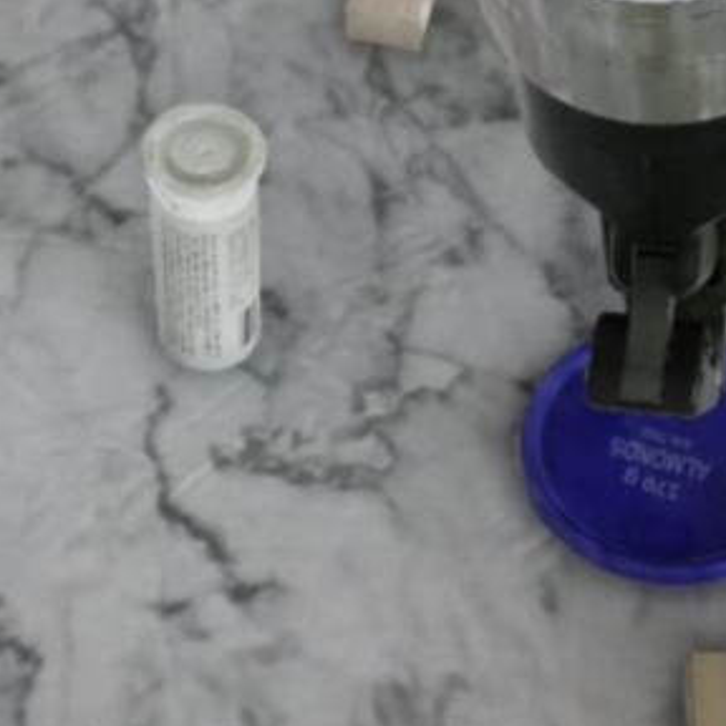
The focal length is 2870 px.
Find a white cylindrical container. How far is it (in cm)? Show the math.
Pixel: (197, 296)
Edges: (156, 283), (259, 278)
Size in the image = √((259 - 156)² + (283 - 278)²) = 103 px
Actual size ≈ 2.9 cm
Depth = focal length × actual size / size in the image = 2870 × 2.9 / 103 = 80.8 cm
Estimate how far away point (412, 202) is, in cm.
89.1
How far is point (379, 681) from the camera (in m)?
0.787
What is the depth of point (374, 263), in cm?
87.5
